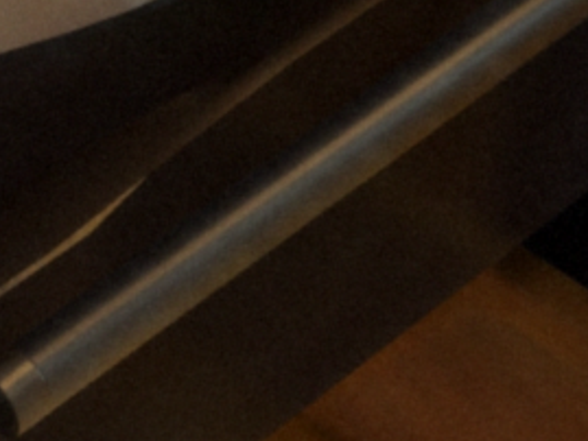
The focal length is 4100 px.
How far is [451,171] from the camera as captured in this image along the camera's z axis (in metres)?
0.88

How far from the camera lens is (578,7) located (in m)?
0.81

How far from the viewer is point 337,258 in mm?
862

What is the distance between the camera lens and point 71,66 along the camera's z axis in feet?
1.54

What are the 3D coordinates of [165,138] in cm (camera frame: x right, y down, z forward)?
(-1.5, -1.0, 47.9)

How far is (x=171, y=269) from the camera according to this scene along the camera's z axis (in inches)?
29.37

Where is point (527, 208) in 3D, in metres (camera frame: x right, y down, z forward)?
(0.052, -0.003, 0.920)

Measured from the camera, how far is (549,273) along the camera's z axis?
0.96 metres

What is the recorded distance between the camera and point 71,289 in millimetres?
786

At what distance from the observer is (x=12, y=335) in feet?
2.55

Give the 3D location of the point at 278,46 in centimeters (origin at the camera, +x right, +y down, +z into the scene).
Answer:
(-0.2, -2.0, 46.7)

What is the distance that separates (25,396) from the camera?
0.72 m
